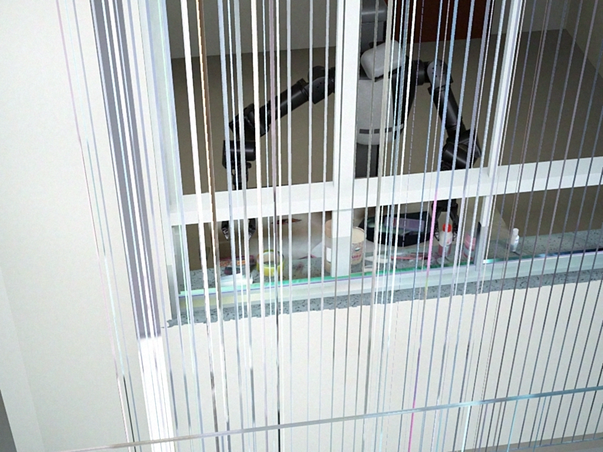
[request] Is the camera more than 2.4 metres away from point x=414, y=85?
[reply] yes
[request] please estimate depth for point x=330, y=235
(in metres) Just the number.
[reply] 3.61
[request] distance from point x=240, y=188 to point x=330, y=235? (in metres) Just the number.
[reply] 0.38
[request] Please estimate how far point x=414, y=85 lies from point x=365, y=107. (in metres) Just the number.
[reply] 0.21
